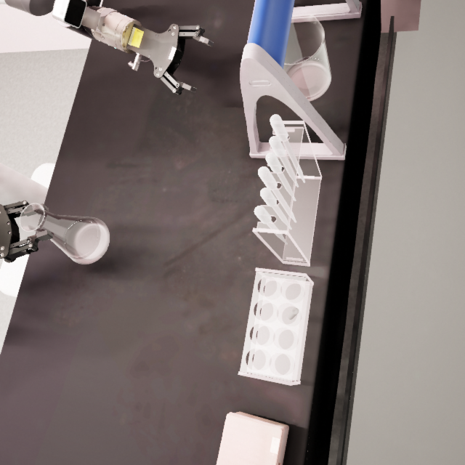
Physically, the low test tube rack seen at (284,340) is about 156 mm in length.
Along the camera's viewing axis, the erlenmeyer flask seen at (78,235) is 737 mm out.
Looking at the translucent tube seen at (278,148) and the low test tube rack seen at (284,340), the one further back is the low test tube rack.
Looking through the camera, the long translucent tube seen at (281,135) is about 584 mm away.
